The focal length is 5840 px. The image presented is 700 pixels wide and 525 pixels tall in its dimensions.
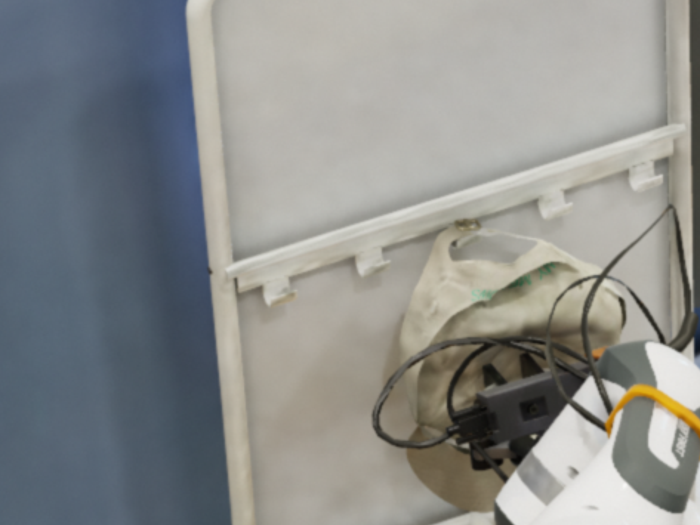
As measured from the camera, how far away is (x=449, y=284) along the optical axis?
433.1 cm

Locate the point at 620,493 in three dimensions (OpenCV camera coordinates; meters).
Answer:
(0.179, 0.153, 3.864)

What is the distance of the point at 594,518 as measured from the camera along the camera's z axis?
3816 mm

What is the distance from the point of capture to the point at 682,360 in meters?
4.063

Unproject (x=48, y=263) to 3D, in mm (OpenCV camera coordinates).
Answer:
(-240, 1, 4650)

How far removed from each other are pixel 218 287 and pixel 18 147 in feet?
1.084

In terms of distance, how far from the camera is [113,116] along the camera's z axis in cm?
462.7

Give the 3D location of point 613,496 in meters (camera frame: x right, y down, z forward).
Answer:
(0.174, 0.154, 3.860)

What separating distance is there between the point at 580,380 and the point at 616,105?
295 mm

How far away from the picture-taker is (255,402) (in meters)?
4.423

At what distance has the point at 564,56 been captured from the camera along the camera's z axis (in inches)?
170.47

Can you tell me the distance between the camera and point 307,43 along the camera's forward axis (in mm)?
4220

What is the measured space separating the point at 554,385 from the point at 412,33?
28.8cm

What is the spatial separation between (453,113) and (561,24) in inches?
4.08

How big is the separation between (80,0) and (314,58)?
378mm

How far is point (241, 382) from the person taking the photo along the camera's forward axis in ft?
14.384

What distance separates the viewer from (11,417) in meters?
4.694
